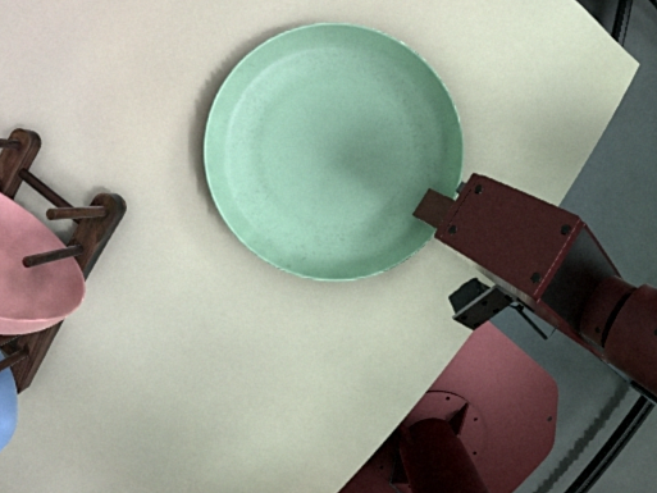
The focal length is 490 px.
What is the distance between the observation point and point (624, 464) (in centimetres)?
128.6

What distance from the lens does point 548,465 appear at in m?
1.27

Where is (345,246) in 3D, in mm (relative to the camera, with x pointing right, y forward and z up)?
(13, 382, 0)

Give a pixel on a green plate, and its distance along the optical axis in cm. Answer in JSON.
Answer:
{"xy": [283, 137], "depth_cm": 37.3}

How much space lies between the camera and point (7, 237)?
34.5 centimetres

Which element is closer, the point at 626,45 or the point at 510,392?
the point at 510,392

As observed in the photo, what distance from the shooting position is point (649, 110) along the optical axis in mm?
1161

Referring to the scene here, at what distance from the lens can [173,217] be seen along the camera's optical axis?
38.3 centimetres

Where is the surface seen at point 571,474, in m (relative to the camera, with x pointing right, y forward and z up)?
(0.752, 1.281, -0.692)

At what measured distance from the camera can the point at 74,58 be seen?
0.36 meters

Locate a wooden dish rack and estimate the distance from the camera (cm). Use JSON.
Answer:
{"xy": [5, 178], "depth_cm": 35.4}

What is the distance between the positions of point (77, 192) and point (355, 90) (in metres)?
0.24

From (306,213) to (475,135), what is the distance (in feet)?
0.49

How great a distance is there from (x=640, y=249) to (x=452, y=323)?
112.1 cm

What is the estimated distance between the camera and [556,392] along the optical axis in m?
1.00

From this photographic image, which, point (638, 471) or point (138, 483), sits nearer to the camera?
point (138, 483)

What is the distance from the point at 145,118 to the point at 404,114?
207mm

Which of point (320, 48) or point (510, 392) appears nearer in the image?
point (320, 48)

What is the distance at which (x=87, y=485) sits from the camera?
0.41 metres
